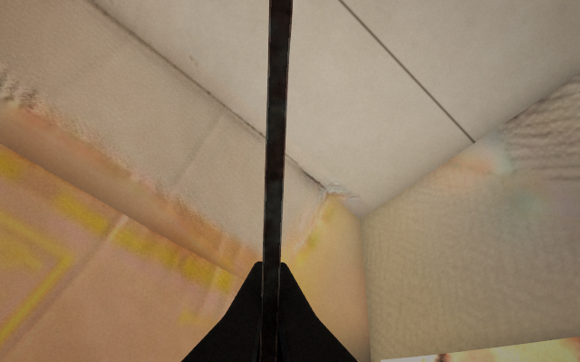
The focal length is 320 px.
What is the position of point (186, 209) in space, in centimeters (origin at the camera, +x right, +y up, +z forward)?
(-7.7, -2.1, 23.7)

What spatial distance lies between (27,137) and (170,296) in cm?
13.5

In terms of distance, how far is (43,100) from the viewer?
0.21 m

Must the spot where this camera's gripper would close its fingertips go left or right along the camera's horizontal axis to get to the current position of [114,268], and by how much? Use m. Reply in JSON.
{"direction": "left", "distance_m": 0.095}

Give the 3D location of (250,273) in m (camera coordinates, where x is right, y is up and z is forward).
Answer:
(-0.011, -0.027, 0.093)

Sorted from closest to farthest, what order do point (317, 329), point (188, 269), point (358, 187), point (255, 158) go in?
1. point (317, 329)
2. point (188, 269)
3. point (255, 158)
4. point (358, 187)

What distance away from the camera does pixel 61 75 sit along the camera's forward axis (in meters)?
0.23

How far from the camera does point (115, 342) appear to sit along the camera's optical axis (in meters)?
0.17

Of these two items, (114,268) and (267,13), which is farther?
(267,13)

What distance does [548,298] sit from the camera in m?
0.18

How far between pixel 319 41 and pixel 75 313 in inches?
9.16

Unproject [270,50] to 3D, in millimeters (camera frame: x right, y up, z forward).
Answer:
(-4, 26, 64)

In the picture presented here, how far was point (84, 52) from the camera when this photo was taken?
240 millimetres

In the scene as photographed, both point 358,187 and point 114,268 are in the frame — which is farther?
point 358,187

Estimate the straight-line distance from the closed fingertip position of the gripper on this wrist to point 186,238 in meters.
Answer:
0.14

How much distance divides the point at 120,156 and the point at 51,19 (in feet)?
0.38

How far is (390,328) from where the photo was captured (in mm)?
254

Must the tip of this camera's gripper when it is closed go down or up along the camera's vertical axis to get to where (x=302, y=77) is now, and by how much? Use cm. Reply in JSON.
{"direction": "up", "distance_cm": 11.6}

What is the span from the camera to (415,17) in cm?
21.6

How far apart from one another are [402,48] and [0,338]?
29.1cm

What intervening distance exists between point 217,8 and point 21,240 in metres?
0.20

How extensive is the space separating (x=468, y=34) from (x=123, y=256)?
26.4cm

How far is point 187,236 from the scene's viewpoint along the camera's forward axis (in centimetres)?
22.8

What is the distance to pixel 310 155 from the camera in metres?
0.31

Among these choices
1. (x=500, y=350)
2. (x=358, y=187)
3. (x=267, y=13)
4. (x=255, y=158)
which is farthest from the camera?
(x=358, y=187)

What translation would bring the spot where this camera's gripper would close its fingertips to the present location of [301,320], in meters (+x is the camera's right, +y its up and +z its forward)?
(0.009, 0.002, -0.038)

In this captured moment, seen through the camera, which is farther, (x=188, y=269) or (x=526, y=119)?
(x=526, y=119)
